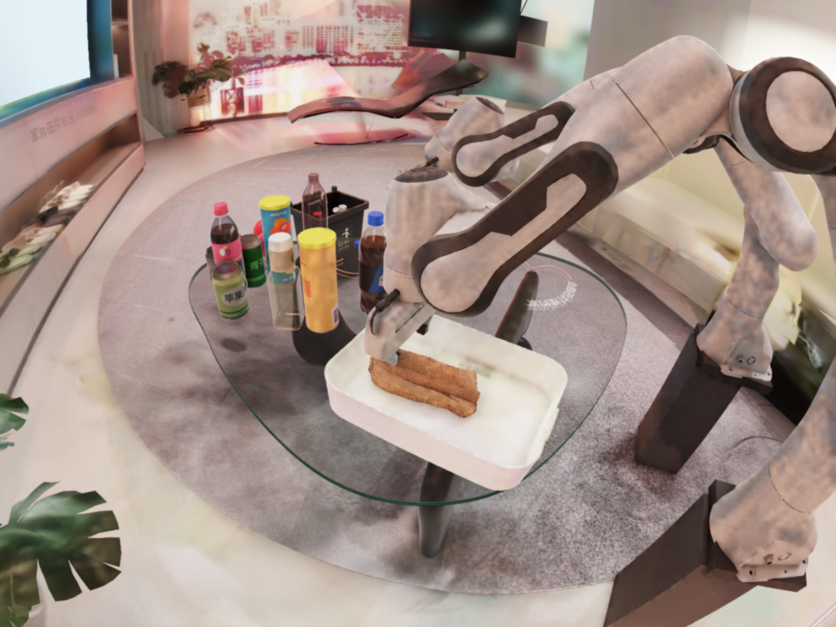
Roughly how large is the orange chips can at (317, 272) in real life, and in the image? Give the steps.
Real size ≈ 21.0 cm
Opposite edges: (316, 227), (319, 333)
Size in pixels = sqrt((319 - 316)^2 + (333 - 227)^2) = 106 px
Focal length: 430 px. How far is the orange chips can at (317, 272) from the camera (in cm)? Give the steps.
Distance from the camera = focal length * real size / size in pixels = 430 * 21.0 / 106 = 85.2 cm
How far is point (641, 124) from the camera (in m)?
0.337
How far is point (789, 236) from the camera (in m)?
0.568
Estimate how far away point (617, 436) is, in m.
1.128
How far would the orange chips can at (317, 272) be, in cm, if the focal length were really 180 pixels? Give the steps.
Distance from the camera = focal length * real size / size in pixels = 180 * 21.0 / 106 = 35.7 cm
